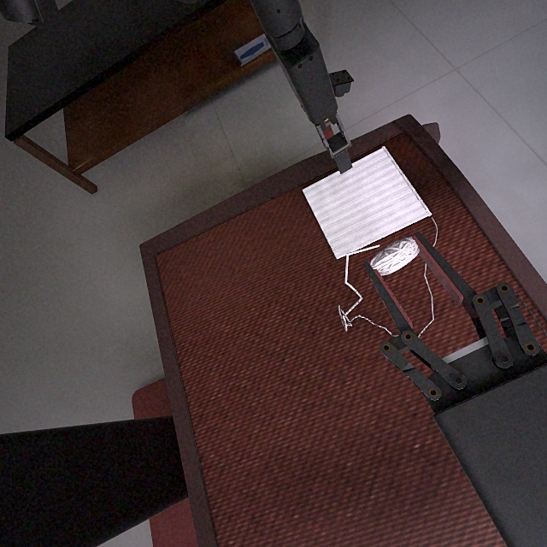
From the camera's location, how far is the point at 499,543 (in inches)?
15.67

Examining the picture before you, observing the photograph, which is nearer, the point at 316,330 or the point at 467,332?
the point at 467,332

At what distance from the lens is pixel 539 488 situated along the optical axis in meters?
0.20

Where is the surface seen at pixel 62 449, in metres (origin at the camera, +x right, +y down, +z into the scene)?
(-0.283, 0.236, 0.442)

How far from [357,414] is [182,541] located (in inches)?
27.88

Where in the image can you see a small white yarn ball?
(396, 261)

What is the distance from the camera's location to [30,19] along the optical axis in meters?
0.43

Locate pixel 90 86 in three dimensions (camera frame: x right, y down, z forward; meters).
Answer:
(-0.613, -0.625, 1.099)

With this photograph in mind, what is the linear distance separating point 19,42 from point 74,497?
69.12 inches

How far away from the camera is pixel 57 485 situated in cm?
41.5

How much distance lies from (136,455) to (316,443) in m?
0.30

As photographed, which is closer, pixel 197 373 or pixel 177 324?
pixel 197 373

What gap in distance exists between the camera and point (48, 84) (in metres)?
1.17

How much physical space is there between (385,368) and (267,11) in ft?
1.57

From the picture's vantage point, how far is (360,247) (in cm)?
56.7

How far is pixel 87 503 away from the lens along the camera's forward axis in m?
0.44

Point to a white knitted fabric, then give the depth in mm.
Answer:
(374,198), 587 mm

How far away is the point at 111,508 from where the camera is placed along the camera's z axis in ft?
1.53
